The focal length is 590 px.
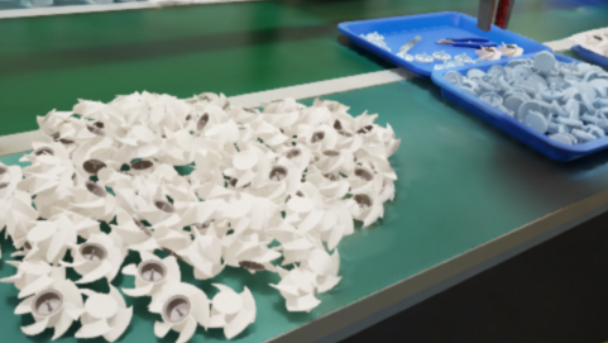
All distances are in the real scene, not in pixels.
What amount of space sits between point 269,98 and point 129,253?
0.362 metres

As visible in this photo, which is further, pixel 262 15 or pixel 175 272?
pixel 262 15

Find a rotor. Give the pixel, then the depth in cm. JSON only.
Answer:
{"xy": [389, 144], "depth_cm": 67.1}

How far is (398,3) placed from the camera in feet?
4.371

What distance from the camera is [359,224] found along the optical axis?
1.953 ft

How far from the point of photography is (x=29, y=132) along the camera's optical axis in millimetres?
665

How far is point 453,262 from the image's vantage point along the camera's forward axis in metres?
0.571

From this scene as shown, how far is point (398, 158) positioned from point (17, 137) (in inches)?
17.36

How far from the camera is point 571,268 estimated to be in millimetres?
1790

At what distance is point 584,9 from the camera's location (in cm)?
149.5

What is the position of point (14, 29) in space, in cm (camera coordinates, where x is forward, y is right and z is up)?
(92.2, -45.8, 22.4)

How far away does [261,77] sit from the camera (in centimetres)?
87.8

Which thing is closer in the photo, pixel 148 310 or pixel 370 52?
pixel 148 310

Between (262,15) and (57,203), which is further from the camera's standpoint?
(262,15)

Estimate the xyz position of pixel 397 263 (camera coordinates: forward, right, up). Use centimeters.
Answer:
(55.1, 8.7, -8.6)

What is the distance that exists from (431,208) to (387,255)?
0.342ft

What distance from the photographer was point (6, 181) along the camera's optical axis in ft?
1.816

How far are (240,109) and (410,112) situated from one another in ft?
0.873
